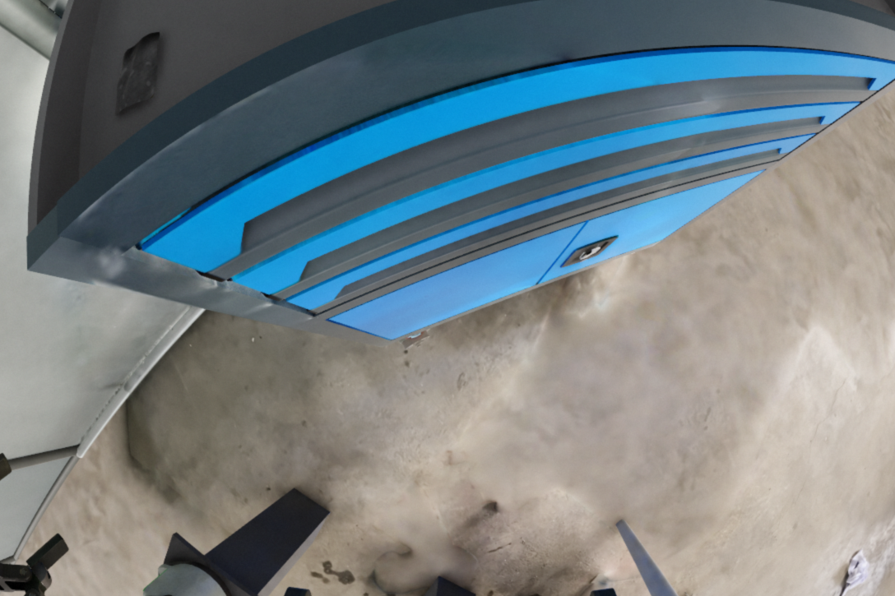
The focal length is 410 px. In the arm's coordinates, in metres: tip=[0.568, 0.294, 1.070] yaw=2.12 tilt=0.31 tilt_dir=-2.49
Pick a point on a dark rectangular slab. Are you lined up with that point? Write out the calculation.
Dark rectangular slab: pixel (144, 56)
Going straight down, the gripper lands at: (463, 386)
Error right in the picture ~ -0.184 m
Error up in the picture ~ 0.257 m
Picture right, in the arm's axes = (cos(yaw), sin(yaw)) = (cos(2.12), sin(2.12)) = (-0.522, 0.853)
Picture up, in the arm's axes = (-sin(yaw), cos(yaw)) = (-0.853, -0.522)
Move = error right * picture right + error up * picture up = -0.184 * (-0.522, 0.853) + 0.257 * (-0.853, -0.522) = (-0.123, -0.291) m
Target = tip + move = (0.568, 0.294) + (-0.123, -0.291) = (0.445, 0.003) m
Distance to move = sqrt((-0.123)**2 + (-0.291)**2) = 0.316 m
Lined up (within 0.02 m)? 0.316 >= 0.02, so no
